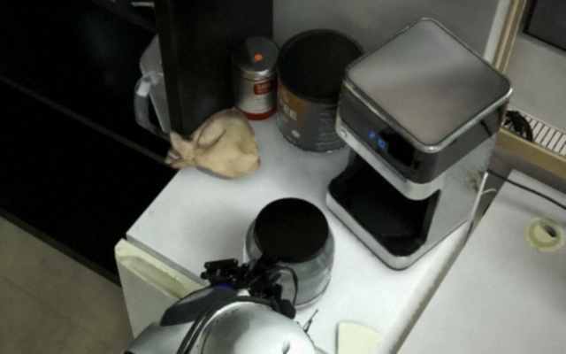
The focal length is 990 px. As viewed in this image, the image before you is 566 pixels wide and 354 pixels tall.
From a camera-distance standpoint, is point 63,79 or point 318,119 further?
point 63,79

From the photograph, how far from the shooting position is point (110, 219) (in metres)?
2.679

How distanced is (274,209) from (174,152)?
300 millimetres

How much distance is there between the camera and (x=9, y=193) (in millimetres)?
2721

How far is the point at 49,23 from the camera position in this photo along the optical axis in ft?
7.202

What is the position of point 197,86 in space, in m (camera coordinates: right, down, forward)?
(-0.152, -0.162, 1.774)

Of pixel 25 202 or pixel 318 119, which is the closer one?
pixel 318 119

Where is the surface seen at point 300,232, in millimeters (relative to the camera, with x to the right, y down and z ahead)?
(27, 87, 1569)

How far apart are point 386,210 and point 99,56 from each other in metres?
0.769

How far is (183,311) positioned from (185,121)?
0.610 metres

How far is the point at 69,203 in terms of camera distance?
270.4 cm

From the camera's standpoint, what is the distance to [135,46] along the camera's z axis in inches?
84.70

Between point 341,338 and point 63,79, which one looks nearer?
point 341,338

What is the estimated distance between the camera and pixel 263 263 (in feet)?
5.027

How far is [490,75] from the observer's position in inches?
59.21

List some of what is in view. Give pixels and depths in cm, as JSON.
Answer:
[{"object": "crumpled beige bag", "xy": [223, 132], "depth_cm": 180.9}, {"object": "coffee maker", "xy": [412, 95], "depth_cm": 148.0}]

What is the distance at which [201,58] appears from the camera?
1734mm

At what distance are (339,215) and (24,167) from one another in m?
1.301
